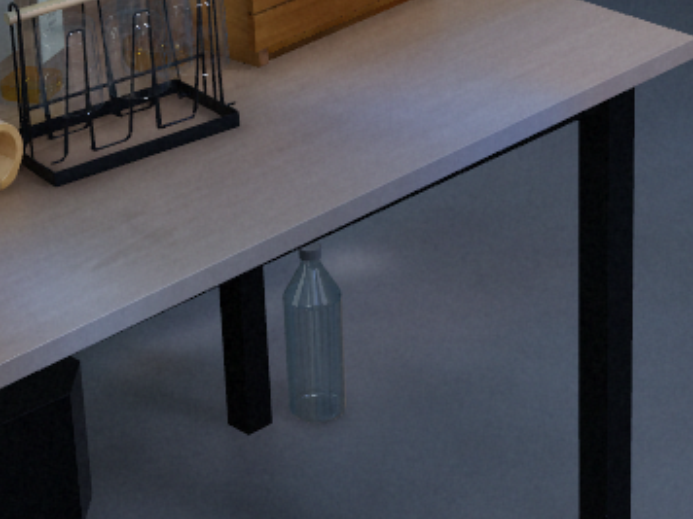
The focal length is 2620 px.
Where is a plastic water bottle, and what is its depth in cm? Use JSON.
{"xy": [308, 311], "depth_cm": 366.7}
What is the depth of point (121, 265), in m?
2.540
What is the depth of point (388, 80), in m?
2.913
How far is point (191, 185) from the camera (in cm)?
269.5
